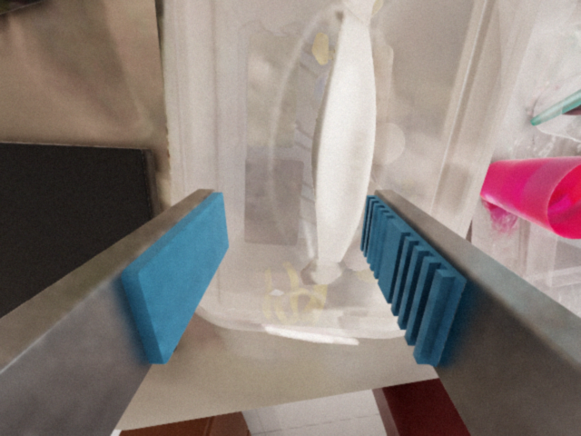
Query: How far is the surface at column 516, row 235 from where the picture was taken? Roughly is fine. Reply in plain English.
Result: 28 centimetres, roughly.
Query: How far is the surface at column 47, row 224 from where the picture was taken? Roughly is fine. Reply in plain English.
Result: The depth is 26 centimetres.
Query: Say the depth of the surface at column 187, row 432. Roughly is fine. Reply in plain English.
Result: About 98 centimetres.
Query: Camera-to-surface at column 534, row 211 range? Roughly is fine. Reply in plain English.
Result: I'd say 19 centimetres.
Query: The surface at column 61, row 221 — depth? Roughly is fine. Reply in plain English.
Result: 26 centimetres from the camera.
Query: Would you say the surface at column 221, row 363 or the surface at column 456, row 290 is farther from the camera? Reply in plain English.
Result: The surface at column 221, row 363, it's more distant.
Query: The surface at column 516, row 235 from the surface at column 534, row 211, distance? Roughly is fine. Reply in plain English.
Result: They're about 11 centimetres apart.
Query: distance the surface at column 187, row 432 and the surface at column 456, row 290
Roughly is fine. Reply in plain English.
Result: Around 136 centimetres.
